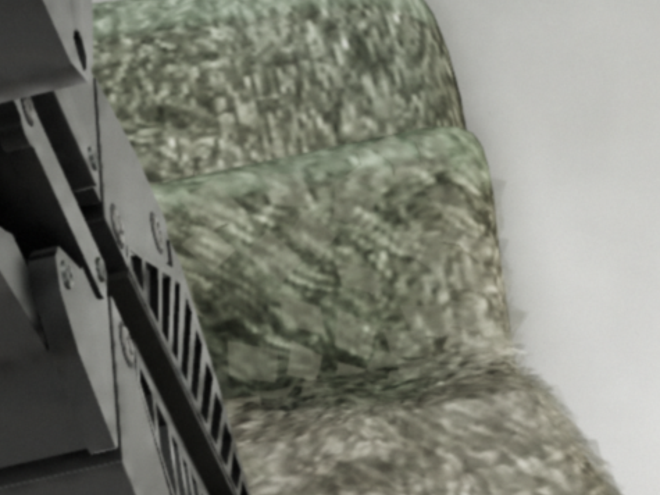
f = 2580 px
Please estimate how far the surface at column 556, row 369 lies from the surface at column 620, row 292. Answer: 1.7 centimeters
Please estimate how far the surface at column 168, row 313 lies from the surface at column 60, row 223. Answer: 5.6 centimeters
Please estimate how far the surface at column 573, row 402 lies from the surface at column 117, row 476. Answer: 16.7 centimeters
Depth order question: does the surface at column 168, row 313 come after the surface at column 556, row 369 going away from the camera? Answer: Nope
